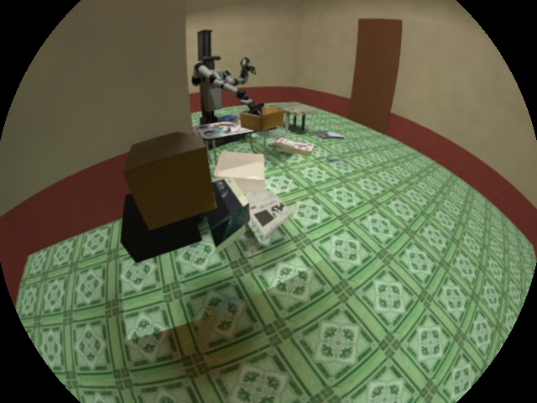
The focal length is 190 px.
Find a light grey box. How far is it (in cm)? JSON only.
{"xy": [268, 217], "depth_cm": 102.1}
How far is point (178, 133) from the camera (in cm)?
80.8
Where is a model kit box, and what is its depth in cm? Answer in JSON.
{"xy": [222, 222], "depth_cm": 78.8}
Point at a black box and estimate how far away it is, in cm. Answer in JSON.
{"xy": [187, 233], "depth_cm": 83.2}
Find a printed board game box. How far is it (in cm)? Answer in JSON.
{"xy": [292, 143], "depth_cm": 175.5}
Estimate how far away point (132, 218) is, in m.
0.764
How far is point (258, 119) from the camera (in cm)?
122.5
